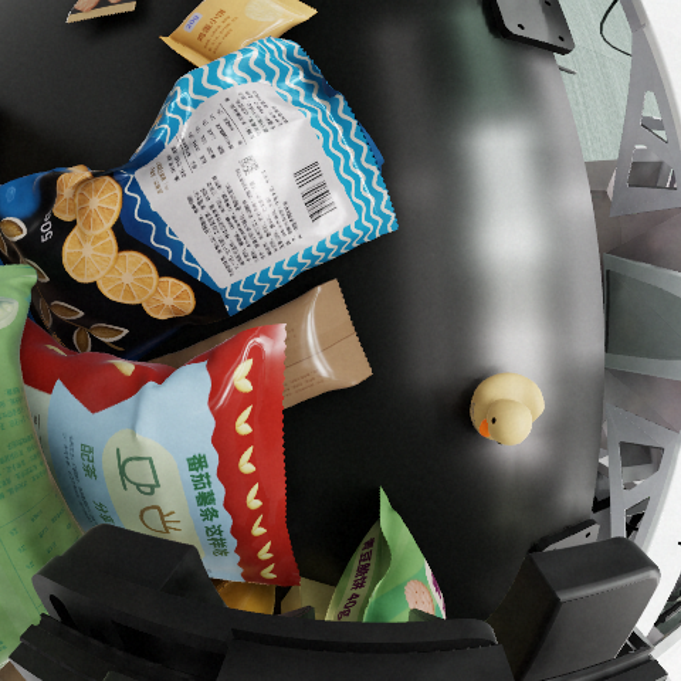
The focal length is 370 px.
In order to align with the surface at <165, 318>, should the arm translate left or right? left
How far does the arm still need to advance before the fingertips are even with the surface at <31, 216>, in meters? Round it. 0.02
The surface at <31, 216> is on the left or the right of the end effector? left
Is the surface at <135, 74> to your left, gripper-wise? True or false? true
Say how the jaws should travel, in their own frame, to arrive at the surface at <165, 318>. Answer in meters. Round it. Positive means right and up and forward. [-0.10, 0.12, 0.06]
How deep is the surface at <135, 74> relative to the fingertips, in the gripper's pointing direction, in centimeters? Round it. 7
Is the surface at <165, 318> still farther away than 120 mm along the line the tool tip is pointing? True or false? false
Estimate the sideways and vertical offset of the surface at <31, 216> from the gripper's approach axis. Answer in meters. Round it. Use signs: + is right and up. [-0.17, 0.17]
